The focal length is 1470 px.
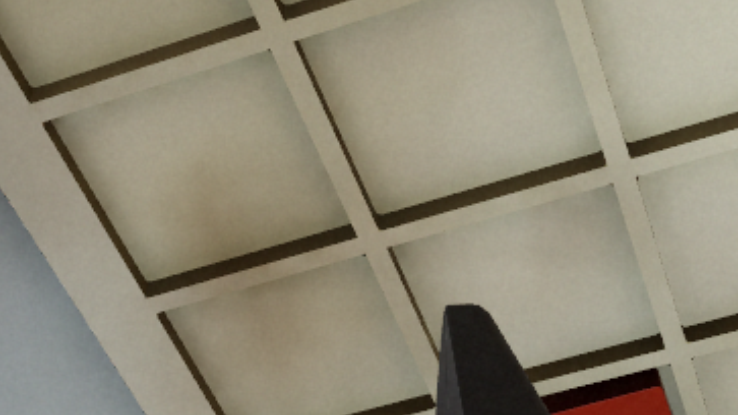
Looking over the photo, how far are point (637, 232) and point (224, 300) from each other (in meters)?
0.05

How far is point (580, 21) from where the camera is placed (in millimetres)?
152

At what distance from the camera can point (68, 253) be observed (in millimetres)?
170

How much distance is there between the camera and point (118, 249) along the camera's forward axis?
0.17 metres

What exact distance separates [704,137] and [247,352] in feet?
0.20

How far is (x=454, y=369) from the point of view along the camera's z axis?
106 millimetres

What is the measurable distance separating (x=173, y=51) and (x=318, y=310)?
4.1 centimetres

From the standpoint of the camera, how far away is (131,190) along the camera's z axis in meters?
0.17

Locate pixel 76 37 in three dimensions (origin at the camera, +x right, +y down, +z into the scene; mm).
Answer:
(-31, -18, 155)

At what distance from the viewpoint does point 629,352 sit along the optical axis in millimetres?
183

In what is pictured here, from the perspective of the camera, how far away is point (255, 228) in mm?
172

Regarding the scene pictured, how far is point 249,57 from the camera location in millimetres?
157

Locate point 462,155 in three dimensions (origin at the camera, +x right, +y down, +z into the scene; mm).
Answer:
(10, -6, 166)

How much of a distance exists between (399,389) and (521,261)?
1.00 inches

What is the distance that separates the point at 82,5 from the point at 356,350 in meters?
0.06

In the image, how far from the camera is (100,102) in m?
0.16

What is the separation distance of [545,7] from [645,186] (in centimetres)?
2.7

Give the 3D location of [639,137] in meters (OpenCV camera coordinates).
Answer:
(0.030, -0.008, 0.165)
